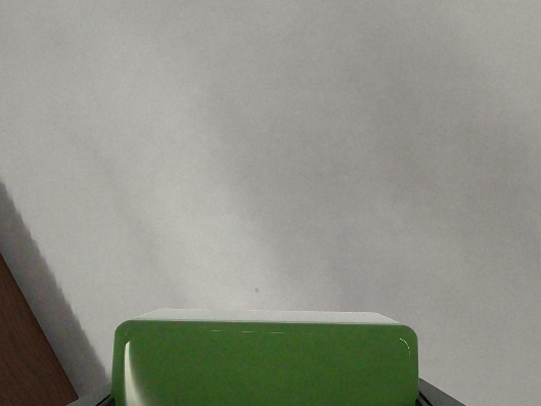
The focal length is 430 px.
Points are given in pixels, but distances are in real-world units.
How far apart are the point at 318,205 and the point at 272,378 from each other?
0.557 feet

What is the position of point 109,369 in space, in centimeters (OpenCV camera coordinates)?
(-8.9, 9.3, 24.0)

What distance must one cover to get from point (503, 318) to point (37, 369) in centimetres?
24.4

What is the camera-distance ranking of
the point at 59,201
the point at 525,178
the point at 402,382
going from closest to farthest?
the point at 402,382 → the point at 525,178 → the point at 59,201

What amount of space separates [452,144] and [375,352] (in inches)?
7.44

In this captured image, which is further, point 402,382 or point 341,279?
point 341,279

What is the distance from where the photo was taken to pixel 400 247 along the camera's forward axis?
9.10 inches

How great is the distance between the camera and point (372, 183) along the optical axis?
0.234m

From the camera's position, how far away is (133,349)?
0.072 meters

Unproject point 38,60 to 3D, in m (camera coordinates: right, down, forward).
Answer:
(-0.135, -0.082, 0.255)

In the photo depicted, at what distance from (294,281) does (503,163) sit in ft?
0.426

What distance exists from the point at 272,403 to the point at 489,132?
8.34 inches

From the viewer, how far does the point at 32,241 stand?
0.248 meters

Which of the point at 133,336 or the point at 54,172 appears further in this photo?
the point at 54,172

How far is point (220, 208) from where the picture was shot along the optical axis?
9.47 inches

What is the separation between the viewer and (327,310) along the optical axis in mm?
232

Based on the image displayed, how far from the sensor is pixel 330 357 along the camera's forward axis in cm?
7.1

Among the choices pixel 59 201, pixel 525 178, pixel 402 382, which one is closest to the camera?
pixel 402 382

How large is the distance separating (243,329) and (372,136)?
0.603 feet

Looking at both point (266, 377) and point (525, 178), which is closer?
point (266, 377)

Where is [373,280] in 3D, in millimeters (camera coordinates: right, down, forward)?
(56, 42, 231)

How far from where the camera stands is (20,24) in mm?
257

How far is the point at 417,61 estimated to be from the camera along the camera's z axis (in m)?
0.236
